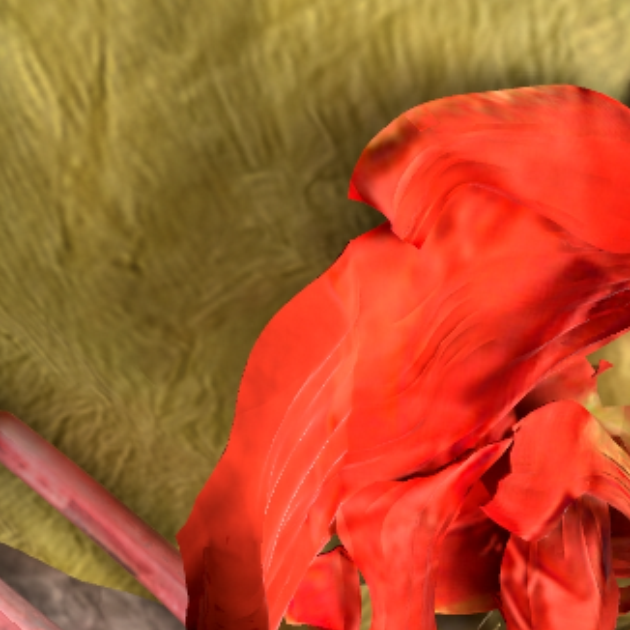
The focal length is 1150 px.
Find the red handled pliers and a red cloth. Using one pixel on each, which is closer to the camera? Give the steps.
Red handled pliers: at (51, 484), depth ≈ 29.8 cm
Red cloth: at (445, 402), depth ≈ 22.6 cm
Depths: 22.6 < 29.8
Answer: red cloth
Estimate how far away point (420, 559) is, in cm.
23.7
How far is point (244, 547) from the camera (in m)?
0.174
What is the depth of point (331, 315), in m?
0.203
